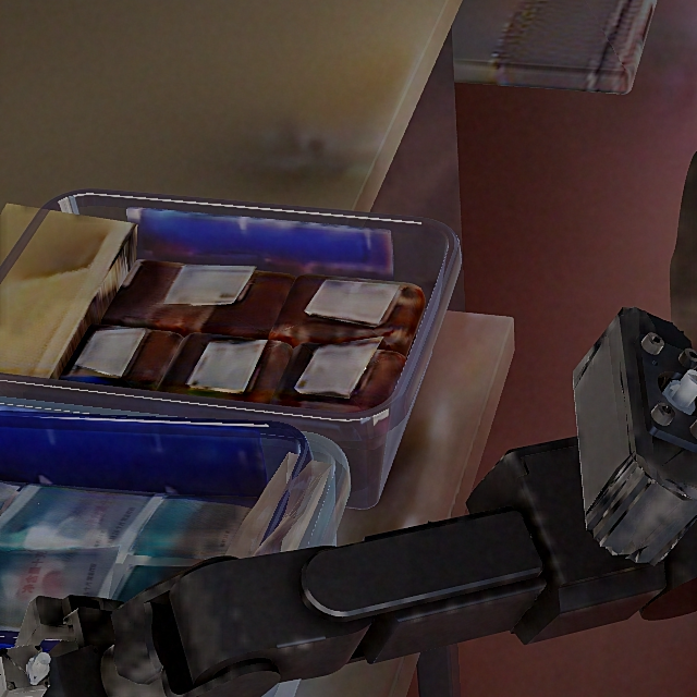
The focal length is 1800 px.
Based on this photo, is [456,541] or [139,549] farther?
[139,549]

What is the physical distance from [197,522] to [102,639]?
11.53 inches

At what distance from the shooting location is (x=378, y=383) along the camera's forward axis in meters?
1.47

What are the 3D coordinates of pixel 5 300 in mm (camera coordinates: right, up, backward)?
(-294, 42, -1546)

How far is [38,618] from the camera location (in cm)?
108.3

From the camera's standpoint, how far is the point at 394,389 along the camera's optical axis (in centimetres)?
147.1

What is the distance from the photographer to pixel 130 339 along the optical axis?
1531 mm

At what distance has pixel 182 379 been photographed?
149.0 cm

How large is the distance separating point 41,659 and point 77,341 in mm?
586

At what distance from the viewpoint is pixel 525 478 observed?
108.8 centimetres

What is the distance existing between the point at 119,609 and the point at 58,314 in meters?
0.54

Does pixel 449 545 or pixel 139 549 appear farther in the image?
pixel 139 549

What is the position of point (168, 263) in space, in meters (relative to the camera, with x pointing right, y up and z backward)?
(-0.165, 0.078, -1.645)

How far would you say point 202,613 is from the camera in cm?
101.0

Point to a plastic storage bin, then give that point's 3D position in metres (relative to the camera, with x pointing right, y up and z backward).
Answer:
(233, 465), at (-0.087, -0.089, -1.365)

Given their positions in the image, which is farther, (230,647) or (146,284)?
(146,284)

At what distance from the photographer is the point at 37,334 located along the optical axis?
152.2 centimetres

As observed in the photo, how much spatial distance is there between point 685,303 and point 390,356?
66.1 cm
